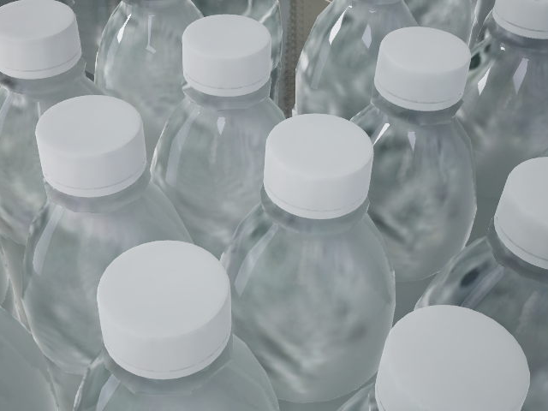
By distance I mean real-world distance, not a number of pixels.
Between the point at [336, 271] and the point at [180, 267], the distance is 0.06 meters.
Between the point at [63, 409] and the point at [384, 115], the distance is 0.14 meters.
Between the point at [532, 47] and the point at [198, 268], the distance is 0.17 meters.
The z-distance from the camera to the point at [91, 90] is 0.26 meters.
